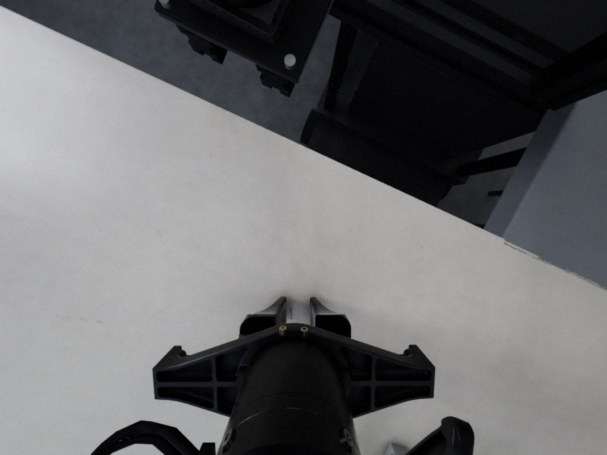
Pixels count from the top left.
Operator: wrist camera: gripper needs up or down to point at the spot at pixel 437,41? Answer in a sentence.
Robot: In image space, the end effector points at the spot at pixel 437,41 after moving up.
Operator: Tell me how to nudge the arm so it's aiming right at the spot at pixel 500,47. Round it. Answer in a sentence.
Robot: You point straight at the spot at pixel 500,47 after moving 0.20 m right and 0.26 m up.
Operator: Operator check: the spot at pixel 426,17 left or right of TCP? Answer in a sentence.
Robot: With respect to the fingers, the spot at pixel 426,17 is located on the right.
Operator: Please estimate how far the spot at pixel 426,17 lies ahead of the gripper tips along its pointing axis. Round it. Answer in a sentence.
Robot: The spot at pixel 426,17 lies ahead of the gripper tips, along the gripper axis, by 0.01 m.
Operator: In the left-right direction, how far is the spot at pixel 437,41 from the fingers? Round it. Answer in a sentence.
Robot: Compared with the fingertips, the spot at pixel 437,41 sits off to the side by 0.14 m right.
